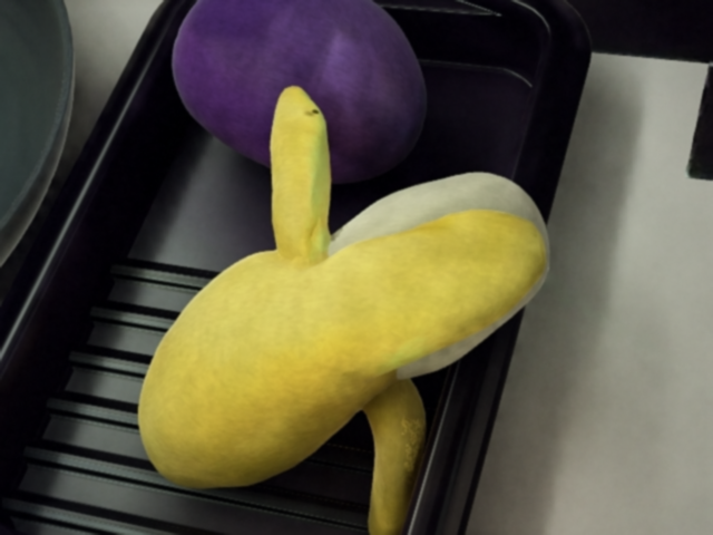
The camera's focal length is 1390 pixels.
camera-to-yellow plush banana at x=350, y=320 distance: 342 millimeters
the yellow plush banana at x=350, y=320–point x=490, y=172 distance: 128 millimeters
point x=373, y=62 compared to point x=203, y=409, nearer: Point x=203, y=409
